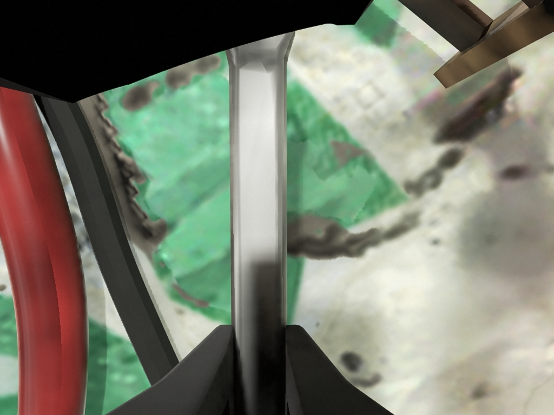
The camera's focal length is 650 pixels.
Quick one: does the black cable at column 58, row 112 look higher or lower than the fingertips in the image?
higher
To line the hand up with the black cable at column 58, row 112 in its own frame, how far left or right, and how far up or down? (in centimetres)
left 5.3cm, then up 3.1cm
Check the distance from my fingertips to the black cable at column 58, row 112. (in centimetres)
8.4cm
